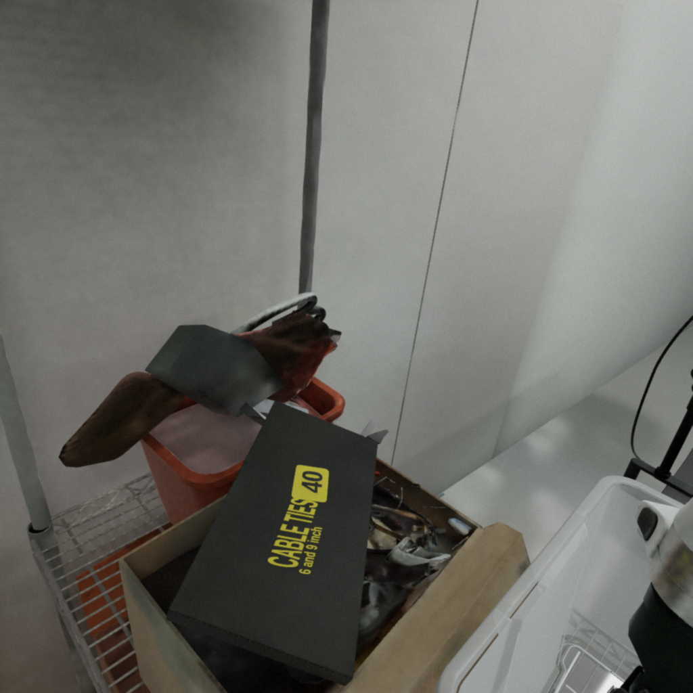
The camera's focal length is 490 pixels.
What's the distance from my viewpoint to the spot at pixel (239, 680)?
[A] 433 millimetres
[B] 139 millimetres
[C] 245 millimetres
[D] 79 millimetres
A
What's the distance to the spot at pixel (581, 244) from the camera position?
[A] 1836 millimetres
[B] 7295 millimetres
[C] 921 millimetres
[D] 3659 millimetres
A
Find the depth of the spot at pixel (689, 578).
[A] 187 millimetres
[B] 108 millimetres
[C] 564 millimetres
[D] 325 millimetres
D
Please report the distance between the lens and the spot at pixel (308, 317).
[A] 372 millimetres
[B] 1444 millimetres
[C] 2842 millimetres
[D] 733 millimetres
D
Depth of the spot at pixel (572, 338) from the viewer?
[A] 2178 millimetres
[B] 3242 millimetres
A
